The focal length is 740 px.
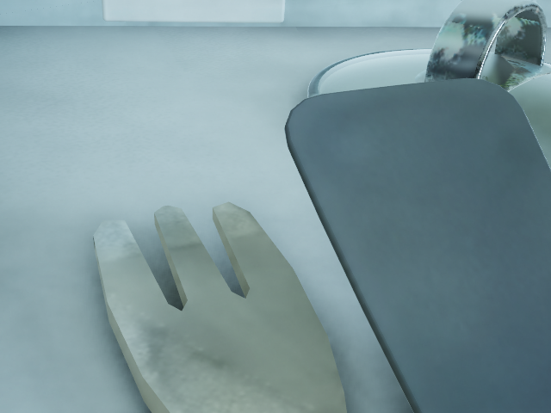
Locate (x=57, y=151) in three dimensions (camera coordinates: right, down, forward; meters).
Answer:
(-0.093, -0.023, 0.317)

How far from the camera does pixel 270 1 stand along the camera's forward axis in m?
0.500

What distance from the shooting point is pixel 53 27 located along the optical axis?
48.4cm

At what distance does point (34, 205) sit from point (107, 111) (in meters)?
0.097

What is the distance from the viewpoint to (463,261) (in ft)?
0.618

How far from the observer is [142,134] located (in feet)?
1.106

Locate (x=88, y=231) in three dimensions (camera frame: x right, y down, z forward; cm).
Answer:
(-6.6, 0.9, 26.0)

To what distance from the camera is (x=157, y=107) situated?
1.204 ft

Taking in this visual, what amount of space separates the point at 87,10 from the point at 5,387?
1.143 feet

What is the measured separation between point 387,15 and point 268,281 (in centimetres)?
34.9

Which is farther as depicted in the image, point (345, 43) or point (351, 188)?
point (345, 43)

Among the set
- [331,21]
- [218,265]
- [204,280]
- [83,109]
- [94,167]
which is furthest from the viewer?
[331,21]

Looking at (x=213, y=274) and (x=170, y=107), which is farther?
(x=170, y=107)

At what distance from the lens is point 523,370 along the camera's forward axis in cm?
17.8

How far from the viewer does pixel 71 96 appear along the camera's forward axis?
375 millimetres

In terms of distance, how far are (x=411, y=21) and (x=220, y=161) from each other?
0.263 meters

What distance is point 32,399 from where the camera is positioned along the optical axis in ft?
0.613
